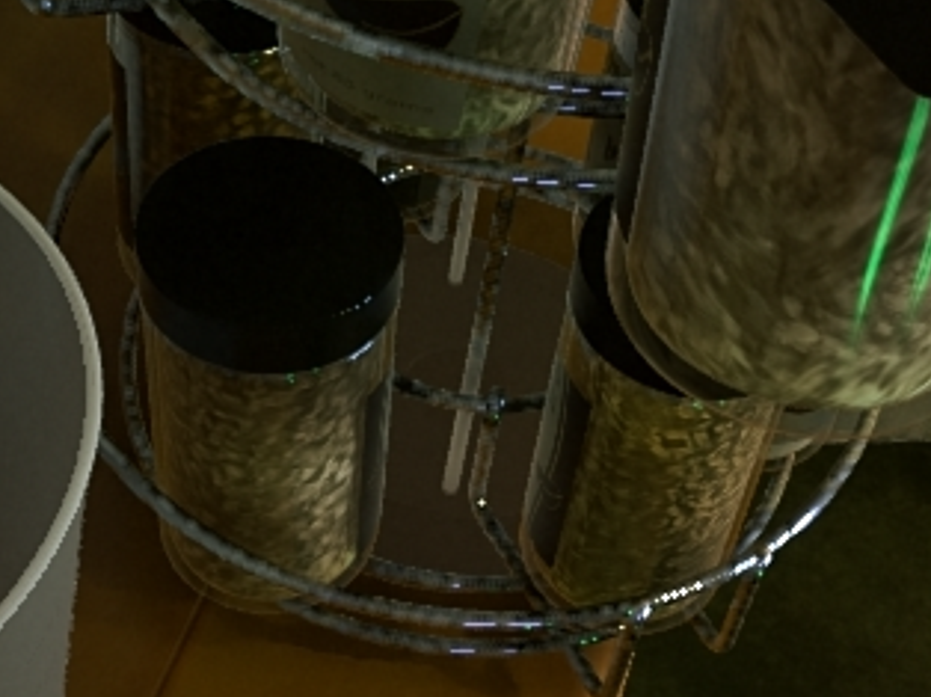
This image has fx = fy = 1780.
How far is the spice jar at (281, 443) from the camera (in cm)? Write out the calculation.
True size: about 4.1 cm
Edges: (154, 443), (387, 443)
Apparent size = 387 - 154 = 233 px
Depth = focal length * true size / apparent size = 1780 * 4.1 / 233 = 31.3 cm
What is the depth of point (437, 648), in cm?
34.9
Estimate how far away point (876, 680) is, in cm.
141.3
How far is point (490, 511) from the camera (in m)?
0.374
